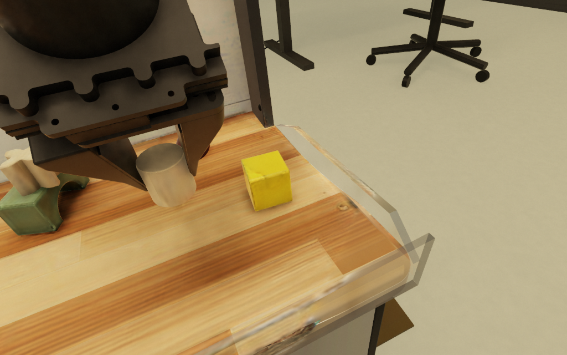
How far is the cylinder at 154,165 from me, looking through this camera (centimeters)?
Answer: 18.3 cm
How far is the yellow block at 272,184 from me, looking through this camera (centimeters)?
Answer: 21.9 cm
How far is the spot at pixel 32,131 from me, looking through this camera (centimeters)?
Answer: 11.4 cm
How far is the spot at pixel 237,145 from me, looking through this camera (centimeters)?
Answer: 30.3 cm
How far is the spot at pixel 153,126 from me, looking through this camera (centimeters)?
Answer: 12.8 cm
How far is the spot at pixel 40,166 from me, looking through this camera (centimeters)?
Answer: 12.5 cm
